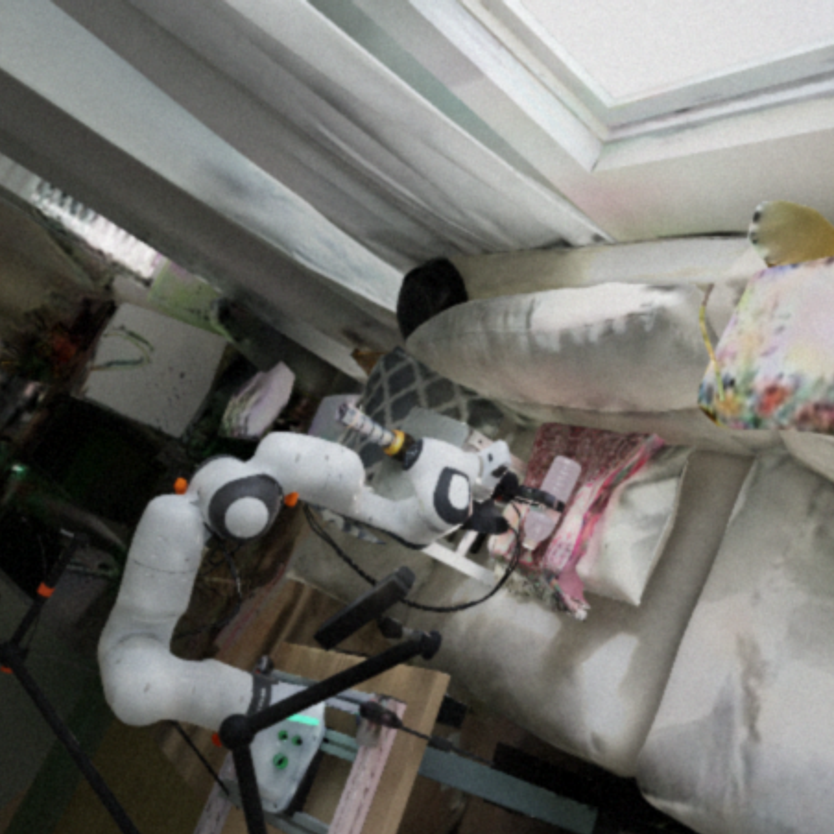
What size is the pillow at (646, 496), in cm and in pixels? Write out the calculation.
Real size: about 32.9 cm
Edges: (602, 595), (671, 443)
Apparent size = sqrt((671 - 602)^2 + (595 - 443)^2) = 167 px
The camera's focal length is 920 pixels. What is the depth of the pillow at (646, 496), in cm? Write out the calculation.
Distance = focal length * real size / apparent size = 920 * 32.9 / 167 = 181.2 cm
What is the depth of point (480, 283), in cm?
228.3
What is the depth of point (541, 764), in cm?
225.6
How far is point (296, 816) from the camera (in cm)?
159.9
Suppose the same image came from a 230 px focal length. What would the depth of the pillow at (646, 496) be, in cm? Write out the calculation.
Distance = focal length * real size / apparent size = 230 * 32.9 / 167 = 45.3 cm
